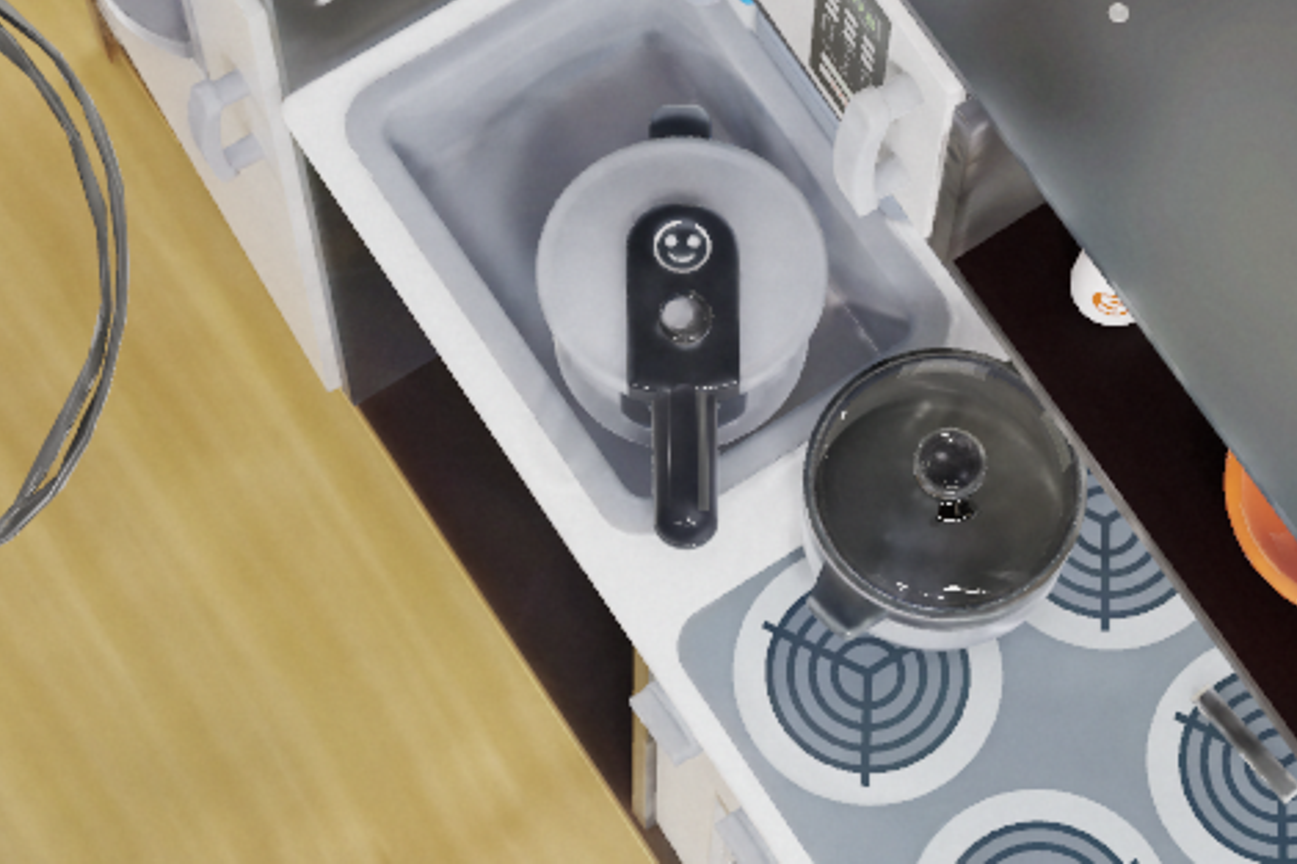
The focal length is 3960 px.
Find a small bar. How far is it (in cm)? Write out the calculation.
Pixel: (1276, 782)
Opposite edges: (1198, 690), (1293, 795)
Size in the image = √((1293 - 1198)² + (795 - 690)²) = 142 px
Actual size ≈ 6.1 cm
Distance from the camera = focal length × actual size / size in the image = 3960 × 6.1 / 142 = 170.1 cm
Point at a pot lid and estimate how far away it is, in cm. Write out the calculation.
Pixel: (898, 470)
Opposite edges: (858, 374), (1021, 601)
Size in the image = √((1021 - 858)² + (601 - 374)²) = 279 px
Actual size ≈ 12.0 cm
Distance from the camera = focal length × actual size / size in the image = 3960 × 12.0 / 279 = 170.3 cm
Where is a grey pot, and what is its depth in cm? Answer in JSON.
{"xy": [931, 636], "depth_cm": 171.3}
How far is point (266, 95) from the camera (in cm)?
184.3
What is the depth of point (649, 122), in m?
1.818
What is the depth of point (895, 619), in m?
1.697
